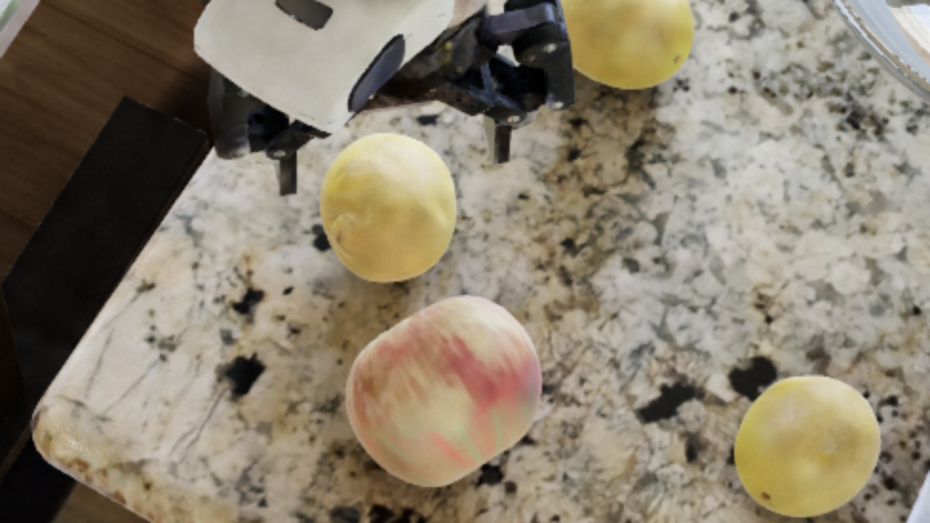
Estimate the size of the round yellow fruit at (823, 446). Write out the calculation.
True size ~ 6.2 cm
Edges: (734, 446), (880, 446)
Size in pixels = 880 - 734 = 146 px
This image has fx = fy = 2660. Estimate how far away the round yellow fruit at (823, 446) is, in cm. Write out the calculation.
Depth = focal length * true size / size in pixels = 2660 * 6.2 / 146 = 113.0 cm
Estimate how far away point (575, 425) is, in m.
1.18
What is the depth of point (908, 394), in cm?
118.5
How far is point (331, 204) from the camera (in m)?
1.17
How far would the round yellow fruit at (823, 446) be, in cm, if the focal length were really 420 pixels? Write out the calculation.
Depth = focal length * true size / size in pixels = 420 * 6.2 / 146 = 17.8 cm
